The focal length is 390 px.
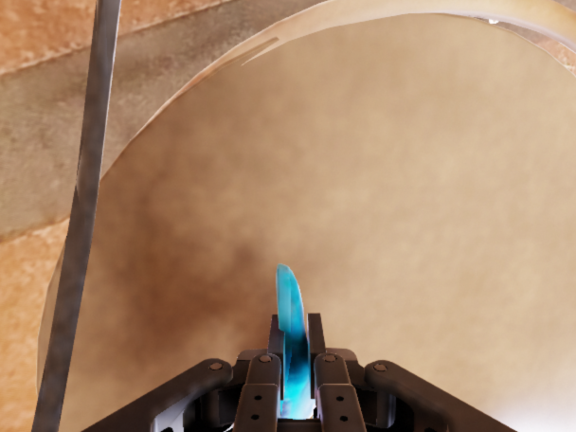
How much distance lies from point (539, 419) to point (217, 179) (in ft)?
1.118

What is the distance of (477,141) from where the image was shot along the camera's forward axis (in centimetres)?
25.5

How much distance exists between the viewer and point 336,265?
10.18 inches

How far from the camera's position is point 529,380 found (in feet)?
1.051

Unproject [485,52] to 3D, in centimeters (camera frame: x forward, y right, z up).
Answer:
(23.5, 11.8, 9.8)

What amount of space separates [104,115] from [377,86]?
0.162m

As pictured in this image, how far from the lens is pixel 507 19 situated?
9.03 inches

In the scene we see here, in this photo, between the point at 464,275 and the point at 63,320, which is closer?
the point at 63,320

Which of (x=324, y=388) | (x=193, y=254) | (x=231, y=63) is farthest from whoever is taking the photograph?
(x=193, y=254)

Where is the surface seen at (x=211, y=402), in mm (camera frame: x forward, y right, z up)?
(143, -28, -67)

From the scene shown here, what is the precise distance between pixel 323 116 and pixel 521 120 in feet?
0.456

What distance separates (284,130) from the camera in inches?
8.62

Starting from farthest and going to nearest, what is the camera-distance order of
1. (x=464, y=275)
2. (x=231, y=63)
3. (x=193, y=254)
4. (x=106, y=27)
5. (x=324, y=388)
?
1. (x=464, y=275)
2. (x=193, y=254)
3. (x=231, y=63)
4. (x=324, y=388)
5. (x=106, y=27)

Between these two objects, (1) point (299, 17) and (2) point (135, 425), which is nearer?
(2) point (135, 425)

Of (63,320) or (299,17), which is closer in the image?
(63,320)

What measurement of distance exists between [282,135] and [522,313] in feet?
0.777

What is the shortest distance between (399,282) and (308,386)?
4.48 inches

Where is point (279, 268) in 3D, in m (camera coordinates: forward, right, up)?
(0.183, -0.004, -0.024)

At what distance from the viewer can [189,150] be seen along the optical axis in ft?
0.683

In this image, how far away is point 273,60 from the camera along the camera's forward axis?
0.205 meters

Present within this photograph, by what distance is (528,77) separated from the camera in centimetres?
24.8

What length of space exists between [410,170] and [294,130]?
82 millimetres

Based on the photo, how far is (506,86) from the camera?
24.6 cm
